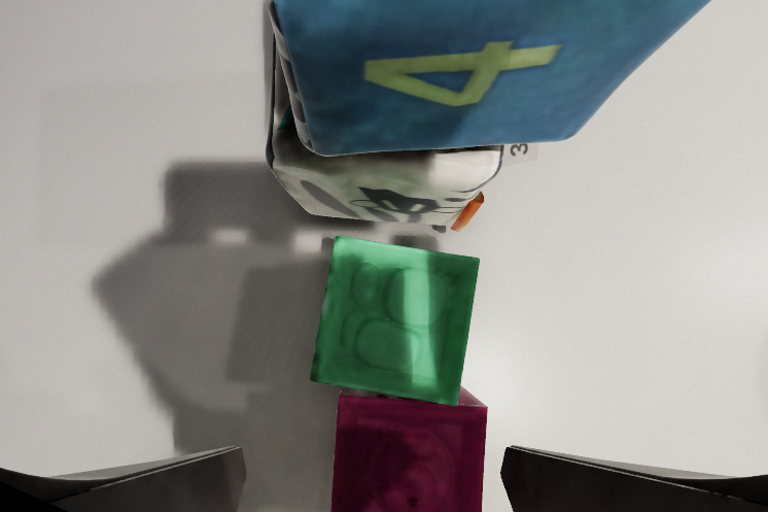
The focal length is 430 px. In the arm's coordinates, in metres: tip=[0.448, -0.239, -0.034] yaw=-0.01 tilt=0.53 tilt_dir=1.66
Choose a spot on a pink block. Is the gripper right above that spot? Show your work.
Pink block: at (428, 465)
Going straight down, the gripper lands at: (375, 429)
Error right in the picture ~ 0.019 m
Error up in the picture ~ -0.013 m
Picture right, in the arm's axes = (cos(yaw), sin(yaw)) = (cos(-0.01), sin(-0.01)) = (1.000, -0.010)
Picture up, in the arm's axes = (-sin(yaw), cos(yaw)) = (0.010, 1.000)
Move = error right * picture right + error up * picture up = 0.019 * (1.000, -0.010) + (-0.013) * (0.010, 1.000) = (0.019, -0.013) m
New position = tip + move = (0.448, -0.239) + (0.019, -0.013) = (0.467, -0.252) m
Length of the move = sqrt(0.019**2 + (-0.013)**2) = 0.023 m
Lined up (within 0.02 m)? 0.023 >= 0.02, so no
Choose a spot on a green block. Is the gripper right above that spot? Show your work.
Green block: at (421, 336)
Going straight down, the gripper lands at: (375, 429)
Error right in the picture ~ 0.017 m
Error up in the picture ~ 0.034 m
Picture right, in the arm's axes = (cos(yaw), sin(yaw)) = (cos(-0.01), sin(-0.01)) = (1.000, -0.010)
Picture up, in the arm's axes = (-sin(yaw), cos(yaw)) = (0.010, 1.000)
Move = error right * picture right + error up * picture up = 0.017 * (1.000, -0.010) + 0.034 * (0.010, 1.000) = (0.017, 0.034) m
New position = tip + move = (0.448, -0.239) + (0.017, 0.034) = (0.465, -0.205) m
Length of the move = sqrt(0.017**2 + 0.034**2) = 0.038 m
Lined up (within 0.02 m)? 0.038 >= 0.02, so no
